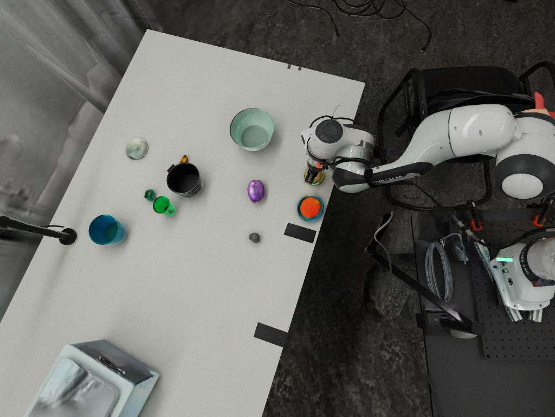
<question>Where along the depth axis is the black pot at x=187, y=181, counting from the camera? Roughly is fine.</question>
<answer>1.3 m</answer>
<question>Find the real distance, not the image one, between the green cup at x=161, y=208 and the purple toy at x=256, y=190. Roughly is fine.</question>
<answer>0.4 m</answer>
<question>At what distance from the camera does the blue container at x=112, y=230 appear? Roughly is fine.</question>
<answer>1.3 m</answer>
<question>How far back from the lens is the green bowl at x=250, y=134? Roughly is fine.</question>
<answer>1.3 m</answer>
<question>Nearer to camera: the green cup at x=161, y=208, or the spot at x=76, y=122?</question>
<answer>The green cup at x=161, y=208</answer>
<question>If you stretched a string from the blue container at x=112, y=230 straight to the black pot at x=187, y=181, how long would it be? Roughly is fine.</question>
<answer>0.3 m</answer>
